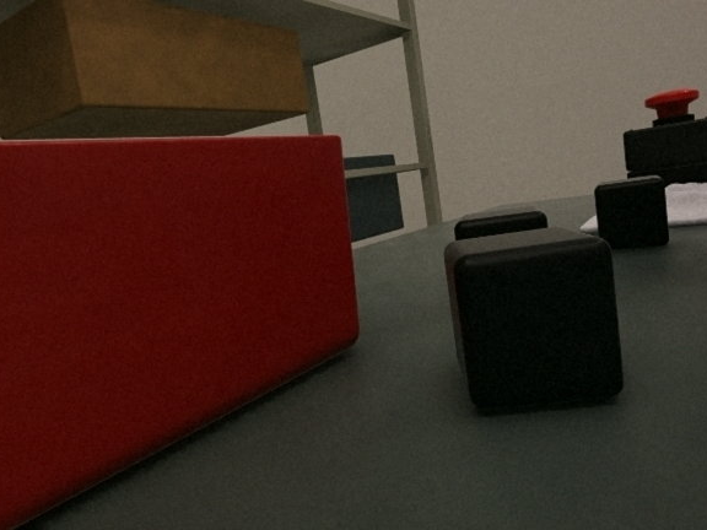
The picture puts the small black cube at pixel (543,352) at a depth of 10cm.
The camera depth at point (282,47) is 134cm.
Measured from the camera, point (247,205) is 13cm away.
